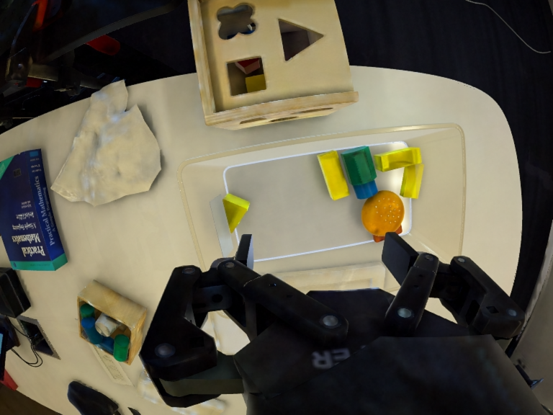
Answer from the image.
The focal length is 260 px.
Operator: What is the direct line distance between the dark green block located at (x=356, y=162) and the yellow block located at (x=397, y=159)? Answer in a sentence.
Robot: distance from the dark green block located at (x=356, y=162) to the yellow block located at (x=397, y=159) is roughly 6.8 centimeters
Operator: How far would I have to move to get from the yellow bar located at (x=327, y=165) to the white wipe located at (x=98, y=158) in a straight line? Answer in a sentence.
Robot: The real-world distance between the yellow bar located at (x=327, y=165) and the white wipe located at (x=98, y=158) is approximately 34.8 centimeters.
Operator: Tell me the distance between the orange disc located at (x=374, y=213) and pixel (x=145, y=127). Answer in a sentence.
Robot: Between the orange disc located at (x=374, y=213) and pixel (x=145, y=127), the distance is 35.7 centimeters.
